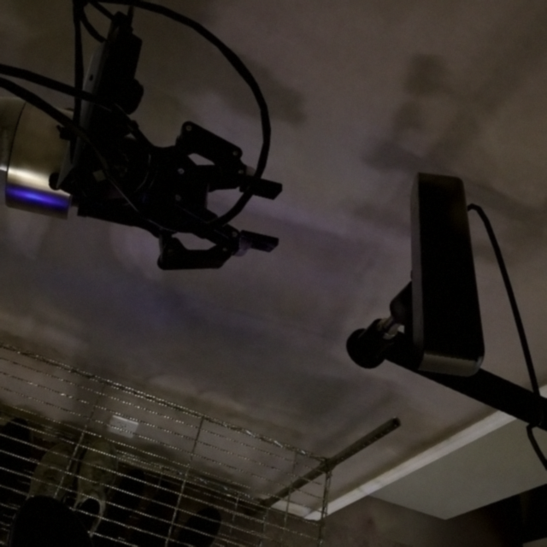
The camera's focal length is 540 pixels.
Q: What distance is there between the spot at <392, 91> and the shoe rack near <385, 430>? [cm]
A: about 72.5 cm
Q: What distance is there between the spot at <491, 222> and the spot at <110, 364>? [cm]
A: about 89.0 cm
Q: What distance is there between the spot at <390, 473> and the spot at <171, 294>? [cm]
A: about 80.5 cm
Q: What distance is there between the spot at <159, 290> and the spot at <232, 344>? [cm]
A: about 20.0 cm
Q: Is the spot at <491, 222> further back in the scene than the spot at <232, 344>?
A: nope
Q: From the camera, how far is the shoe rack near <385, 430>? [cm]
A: about 111.2 cm
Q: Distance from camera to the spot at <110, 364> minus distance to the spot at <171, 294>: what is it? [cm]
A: about 24.8 cm
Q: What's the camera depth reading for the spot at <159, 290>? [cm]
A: about 100.3 cm
